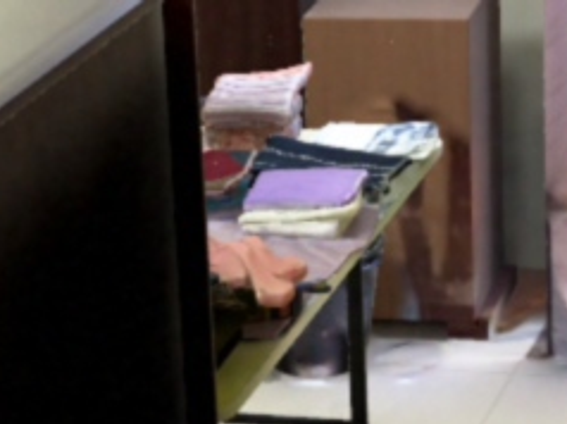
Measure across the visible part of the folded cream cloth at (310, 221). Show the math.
True span: about 17.9 cm
Edge pixels: (258, 233), (357, 212)
Span in the image = sqrt((357 - 258)^2 + (233 - 212)^2) = 101 px
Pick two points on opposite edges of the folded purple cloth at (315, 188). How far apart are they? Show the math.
True span: about 20.1 cm
Edge pixels: (248, 192), (361, 187)
Span in the image = sqrt((361 - 248)^2 + (192 - 187)^2) = 113 px
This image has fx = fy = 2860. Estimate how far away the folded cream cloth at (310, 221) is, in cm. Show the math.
Depth = focal length * true span / span in the image = 2860 * 17.9 / 101 = 506.9 cm
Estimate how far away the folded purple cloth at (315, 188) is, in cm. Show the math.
Depth = focal length * true span / span in the image = 2860 * 20.1 / 113 = 508.7 cm
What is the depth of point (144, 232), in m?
3.877
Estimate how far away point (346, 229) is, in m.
4.895
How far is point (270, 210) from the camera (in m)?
4.911
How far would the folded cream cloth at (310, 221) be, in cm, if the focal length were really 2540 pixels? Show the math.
Depth = focal length * true span / span in the image = 2540 * 17.9 / 101 = 450.2 cm
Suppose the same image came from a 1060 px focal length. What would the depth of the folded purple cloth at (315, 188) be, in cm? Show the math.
Depth = focal length * true span / span in the image = 1060 * 20.1 / 113 = 188.5 cm
